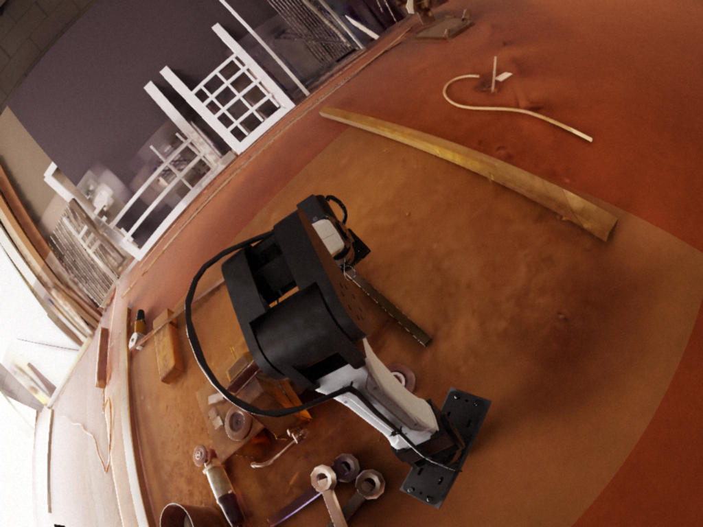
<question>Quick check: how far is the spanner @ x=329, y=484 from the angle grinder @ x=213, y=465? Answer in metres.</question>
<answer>0.389</answer>
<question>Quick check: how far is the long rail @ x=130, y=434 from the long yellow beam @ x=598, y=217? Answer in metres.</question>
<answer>1.831</answer>
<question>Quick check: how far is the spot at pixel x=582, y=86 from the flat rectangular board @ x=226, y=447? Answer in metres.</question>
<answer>1.763</answer>
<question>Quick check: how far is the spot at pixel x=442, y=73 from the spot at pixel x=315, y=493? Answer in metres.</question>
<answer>1.846</answer>
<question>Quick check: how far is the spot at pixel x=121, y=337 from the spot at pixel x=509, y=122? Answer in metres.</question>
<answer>2.240</answer>
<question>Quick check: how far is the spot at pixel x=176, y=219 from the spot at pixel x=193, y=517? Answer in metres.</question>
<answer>2.063</answer>
